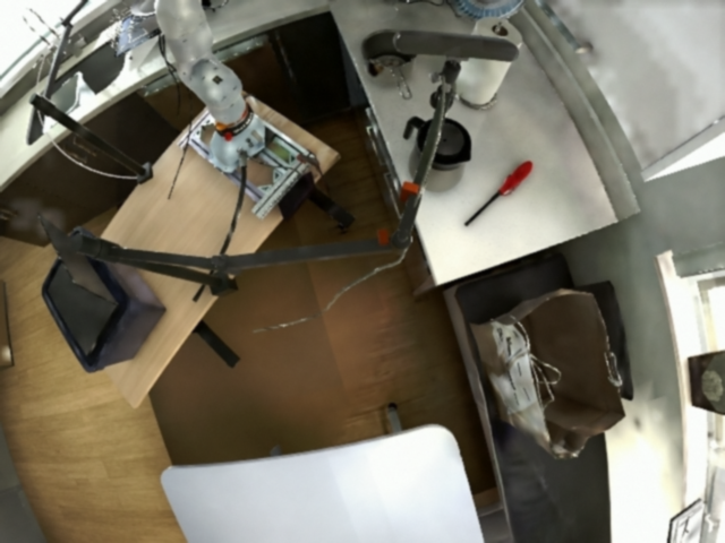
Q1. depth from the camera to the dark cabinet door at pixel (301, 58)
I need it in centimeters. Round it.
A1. 132 cm

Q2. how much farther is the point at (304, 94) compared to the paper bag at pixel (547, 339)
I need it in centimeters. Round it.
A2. 46 cm

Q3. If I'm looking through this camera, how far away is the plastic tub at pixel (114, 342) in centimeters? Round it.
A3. 86 cm

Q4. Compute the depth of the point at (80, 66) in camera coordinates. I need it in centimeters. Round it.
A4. 118 cm

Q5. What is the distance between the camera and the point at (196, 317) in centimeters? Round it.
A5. 107 cm

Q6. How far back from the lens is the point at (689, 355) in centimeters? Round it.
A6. 64 cm

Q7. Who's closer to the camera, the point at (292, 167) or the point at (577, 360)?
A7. the point at (577, 360)

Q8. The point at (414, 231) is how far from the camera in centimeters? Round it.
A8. 111 cm

